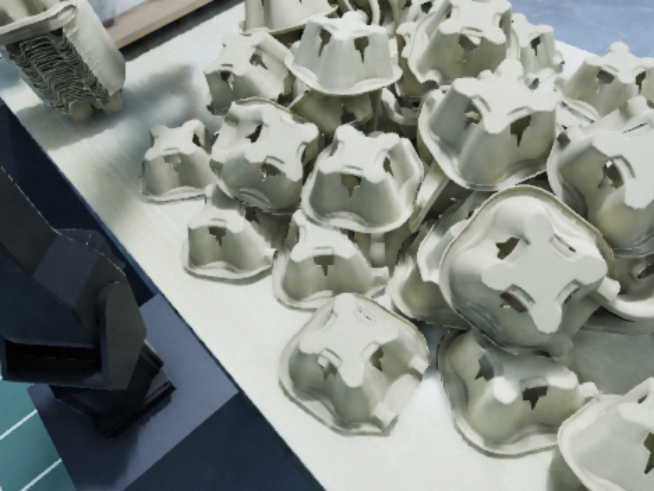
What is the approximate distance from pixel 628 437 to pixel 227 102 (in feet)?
1.541

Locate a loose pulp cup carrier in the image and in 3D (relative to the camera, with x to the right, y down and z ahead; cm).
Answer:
[498,408], at (12.1, 11.5, 34.1)

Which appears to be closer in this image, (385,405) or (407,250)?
(385,405)

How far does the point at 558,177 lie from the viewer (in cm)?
37.2

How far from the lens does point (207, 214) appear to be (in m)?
0.474

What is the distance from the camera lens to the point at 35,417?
76.2cm

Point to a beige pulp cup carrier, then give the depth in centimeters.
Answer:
(52, 28), 54.5 centimeters

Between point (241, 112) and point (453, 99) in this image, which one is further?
point (241, 112)

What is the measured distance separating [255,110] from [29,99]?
0.471 m

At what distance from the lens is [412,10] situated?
25.33 inches

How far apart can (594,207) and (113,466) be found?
421 mm

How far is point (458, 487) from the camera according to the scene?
1.146 feet

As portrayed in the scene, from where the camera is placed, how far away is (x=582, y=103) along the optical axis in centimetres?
56.7

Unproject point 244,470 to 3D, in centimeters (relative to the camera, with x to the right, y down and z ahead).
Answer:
(-8.9, 24.4, 52.6)

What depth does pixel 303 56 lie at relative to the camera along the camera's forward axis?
1.612 feet

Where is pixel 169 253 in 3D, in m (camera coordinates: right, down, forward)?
(-0.166, 0.008, 0.513)

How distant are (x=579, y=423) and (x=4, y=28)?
0.673 metres

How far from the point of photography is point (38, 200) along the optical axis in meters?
0.843

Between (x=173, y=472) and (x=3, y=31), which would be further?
(x=3, y=31)
